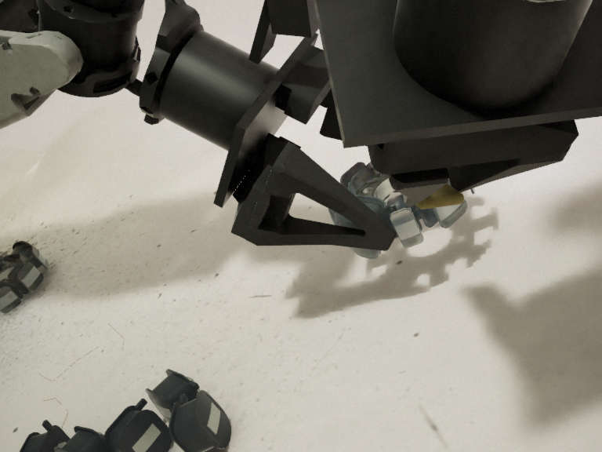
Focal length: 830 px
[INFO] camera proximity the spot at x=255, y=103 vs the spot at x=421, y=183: the spot at x=421, y=183
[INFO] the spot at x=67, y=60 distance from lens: 46.2 cm
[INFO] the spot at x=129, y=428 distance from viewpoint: 47.0 cm
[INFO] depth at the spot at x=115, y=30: 47.2 cm
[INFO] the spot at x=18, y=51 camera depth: 46.8 cm
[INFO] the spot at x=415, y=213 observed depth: 46.2 cm
